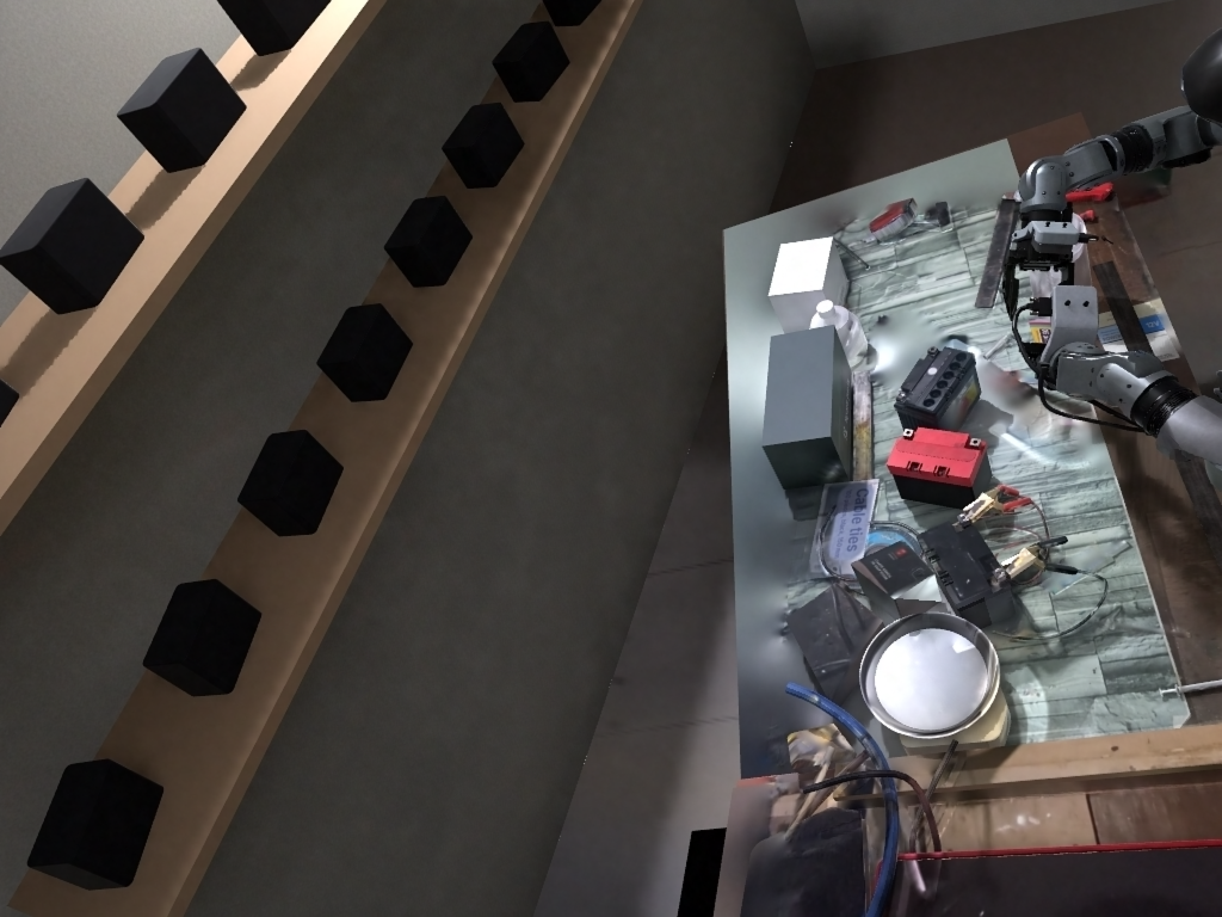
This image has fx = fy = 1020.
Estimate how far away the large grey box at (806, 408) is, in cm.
157.9
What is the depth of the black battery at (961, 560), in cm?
124.6
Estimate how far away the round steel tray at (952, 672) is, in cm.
118.0
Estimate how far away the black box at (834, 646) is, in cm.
127.5
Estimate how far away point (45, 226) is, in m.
1.04
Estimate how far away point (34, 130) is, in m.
1.19
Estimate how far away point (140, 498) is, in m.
1.31
